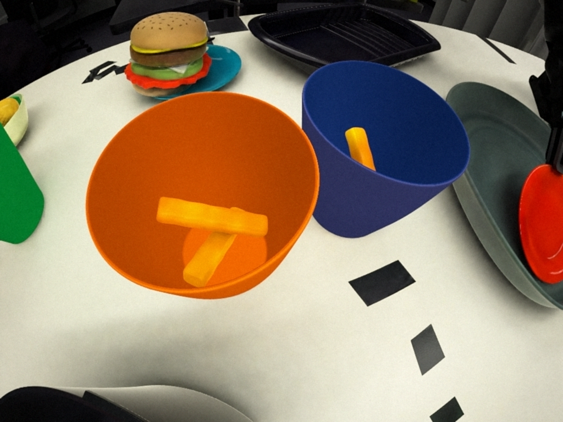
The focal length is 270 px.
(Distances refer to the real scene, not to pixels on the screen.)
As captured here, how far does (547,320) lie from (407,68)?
307 mm

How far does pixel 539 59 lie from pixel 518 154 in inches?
33.70

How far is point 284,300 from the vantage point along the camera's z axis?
0.139 meters

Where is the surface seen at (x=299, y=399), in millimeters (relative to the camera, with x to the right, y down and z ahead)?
(9, 97, 114)

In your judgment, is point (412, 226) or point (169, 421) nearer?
point (169, 421)

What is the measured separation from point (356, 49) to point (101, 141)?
290 millimetres

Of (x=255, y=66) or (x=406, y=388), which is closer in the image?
(x=406, y=388)

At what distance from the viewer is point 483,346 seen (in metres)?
0.126

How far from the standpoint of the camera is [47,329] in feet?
0.371

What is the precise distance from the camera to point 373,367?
0.402 ft

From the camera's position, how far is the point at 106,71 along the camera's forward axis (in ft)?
0.779

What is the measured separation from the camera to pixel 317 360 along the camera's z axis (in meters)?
0.124

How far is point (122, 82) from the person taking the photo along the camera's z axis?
0.741 feet

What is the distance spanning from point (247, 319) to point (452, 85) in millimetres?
345

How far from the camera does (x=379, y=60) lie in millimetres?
212

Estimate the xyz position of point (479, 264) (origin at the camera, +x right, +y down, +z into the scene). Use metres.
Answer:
(0.144, 0.038, 0.154)

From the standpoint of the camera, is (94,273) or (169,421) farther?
(94,273)
